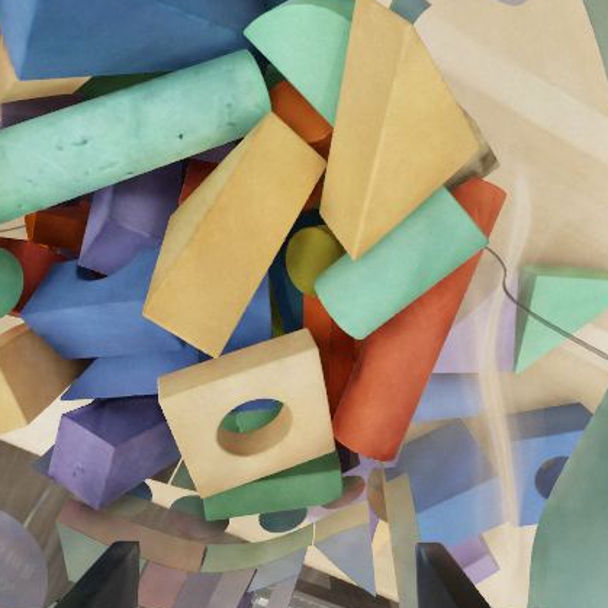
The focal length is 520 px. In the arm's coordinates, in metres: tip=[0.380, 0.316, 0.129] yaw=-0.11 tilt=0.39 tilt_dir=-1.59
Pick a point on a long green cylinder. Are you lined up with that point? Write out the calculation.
Long green cylinder: pixel (129, 141)
Going straight down, the gripper lands at: (276, 371)
Offset right in the picture ≈ -0.064 m
Offset up in the picture ≈ 0.102 m
Picture right, in the arm's axes = (cos(yaw), sin(yaw)) = (cos(-0.11), sin(-0.11)) = (0.994, -0.110)
Picture up, in the arm's axes = (-sin(yaw), cos(yaw)) = (0.110, 0.994)
Move = offset right × picture right + offset up × picture up = -0.064 × (0.994, -0.110) + 0.102 × (0.110, 0.994) = (-0.052, 0.108) m
Target = tip + move = (0.380, 0.316) + (-0.052, 0.108) = (0.328, 0.424) m
Distance to move = √((-0.052)² + 0.108²) = 0.120 m
Lined up (within 0.02 m)? 0.120 ≥ 0.02, so no
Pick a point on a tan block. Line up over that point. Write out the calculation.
Tan block: pixel (296, 369)
Going straight down, the gripper lands at: (276, 371)
Offset right in the picture ≈ 0.009 m
Offset up in the picture ≈ 0.000 m
Picture right, in the arm's axes = (cos(yaw), sin(yaw)) = (cos(-0.11), sin(-0.11)) = (0.994, -0.110)
Picture up, in the arm's axes = (-sin(yaw), cos(yaw)) = (0.110, 0.994)
Move = offset right × picture right + offset up × picture up = 0.009 × (0.994, -0.110) + 0.000 × (0.110, 0.994) = (0.009, -0.001) m
Target = tip + move = (0.380, 0.316) + (0.009, -0.001) = (0.389, 0.315) m
Distance to move = √(0.009² + (-0.001)²) = 0.009 m
Lined up to begin with (within 0.02 m)? 0.009 < 0.02, so yes
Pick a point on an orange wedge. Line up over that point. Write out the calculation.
Orange wedge: pixel (375, 153)
Going straight down, the gripper lands at: (276, 371)
Offset right in the picture ≈ 0.039 m
Offset up in the picture ≈ 0.097 m
Picture right, in the arm's axes = (cos(yaw), sin(yaw)) = (cos(-0.11), sin(-0.11)) = (0.994, -0.110)
Picture up, in the arm's axes = (-sin(yaw), cos(yaw)) = (0.110, 0.994)
Move = offset right × picture right + offset up × picture up = 0.039 × (0.994, -0.110) + 0.097 × (0.110, 0.994) = (0.049, 0.092) m
Target = tip + move = (0.380, 0.316) + (0.049, 0.092) = (0.429, 0.408) m
Distance to move = √(0.049² + 0.092²) = 0.104 m
Lined up to begin with (within 0.02 m)? 0.104 ≥ 0.02, so no
